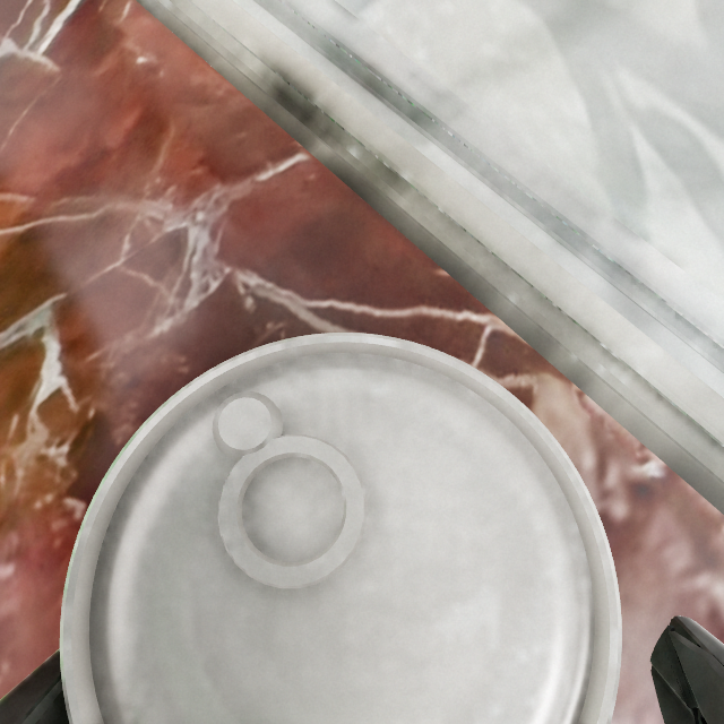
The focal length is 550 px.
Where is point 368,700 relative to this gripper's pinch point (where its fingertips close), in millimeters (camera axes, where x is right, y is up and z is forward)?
(-4, 5, -24)

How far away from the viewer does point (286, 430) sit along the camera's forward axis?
8.4 centimetres

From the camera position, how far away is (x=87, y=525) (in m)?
0.08

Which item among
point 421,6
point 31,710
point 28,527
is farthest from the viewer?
point 421,6

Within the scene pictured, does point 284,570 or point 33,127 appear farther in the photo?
point 33,127

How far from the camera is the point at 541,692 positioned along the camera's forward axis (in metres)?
0.07

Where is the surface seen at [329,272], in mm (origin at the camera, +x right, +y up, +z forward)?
(-9, 25, 155)

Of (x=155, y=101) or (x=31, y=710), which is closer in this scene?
(x=31, y=710)

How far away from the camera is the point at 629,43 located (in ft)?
0.52

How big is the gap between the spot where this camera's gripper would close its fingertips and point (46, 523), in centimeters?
9.1

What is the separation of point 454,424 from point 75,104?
16.4 cm

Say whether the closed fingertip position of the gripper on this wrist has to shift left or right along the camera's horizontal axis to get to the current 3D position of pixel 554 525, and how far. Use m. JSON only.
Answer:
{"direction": "right", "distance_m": 0.023}

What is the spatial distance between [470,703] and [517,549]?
2.1cm

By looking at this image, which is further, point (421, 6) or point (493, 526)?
point (421, 6)

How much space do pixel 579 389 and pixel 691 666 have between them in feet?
0.24

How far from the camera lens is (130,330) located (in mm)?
150

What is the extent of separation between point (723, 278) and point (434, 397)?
16.3 cm

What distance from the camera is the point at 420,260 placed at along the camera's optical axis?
15.6cm

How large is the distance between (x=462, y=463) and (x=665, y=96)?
0.14 meters

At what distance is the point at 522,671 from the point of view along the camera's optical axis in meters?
0.07

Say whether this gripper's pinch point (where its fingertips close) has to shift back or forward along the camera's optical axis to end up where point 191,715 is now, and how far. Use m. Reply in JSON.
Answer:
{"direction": "back", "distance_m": 0.024}

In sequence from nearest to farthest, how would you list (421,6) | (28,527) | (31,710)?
(31,710) → (28,527) → (421,6)

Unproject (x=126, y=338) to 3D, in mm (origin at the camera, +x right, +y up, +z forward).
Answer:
(-64, 6, 149)

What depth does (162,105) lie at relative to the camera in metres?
0.17

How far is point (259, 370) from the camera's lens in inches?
3.43

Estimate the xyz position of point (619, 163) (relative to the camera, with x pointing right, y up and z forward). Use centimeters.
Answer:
(9.0, 7.0, 19.2)

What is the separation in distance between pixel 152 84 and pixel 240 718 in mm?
177
